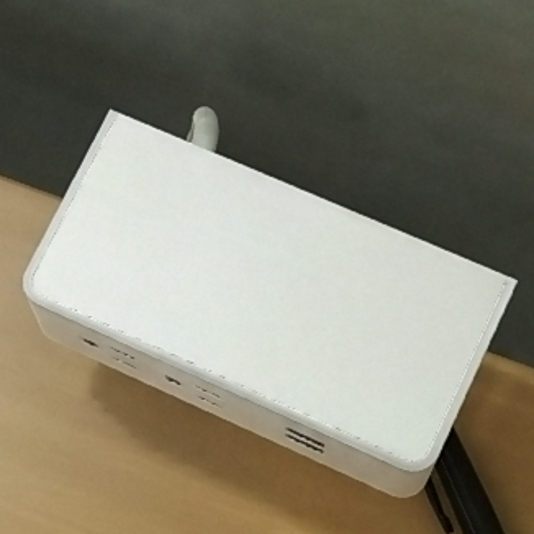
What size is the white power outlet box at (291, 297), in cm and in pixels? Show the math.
True span ≈ 14.0 cm
Edges: (65, 194), (473, 381)
Span in the image = √((473 − 65)² + (381 − 194)²) = 449 px
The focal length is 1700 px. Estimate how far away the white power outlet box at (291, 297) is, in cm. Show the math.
Depth = focal length × true span ÷ span in the image = 1700 × 14.0 ÷ 449 = 53.0 cm
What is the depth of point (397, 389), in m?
0.515
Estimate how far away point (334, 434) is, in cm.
51.3
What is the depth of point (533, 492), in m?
0.582
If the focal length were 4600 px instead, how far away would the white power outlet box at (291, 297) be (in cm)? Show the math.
Depth = focal length × true span ÷ span in the image = 4600 × 14.0 ÷ 449 = 143.4 cm
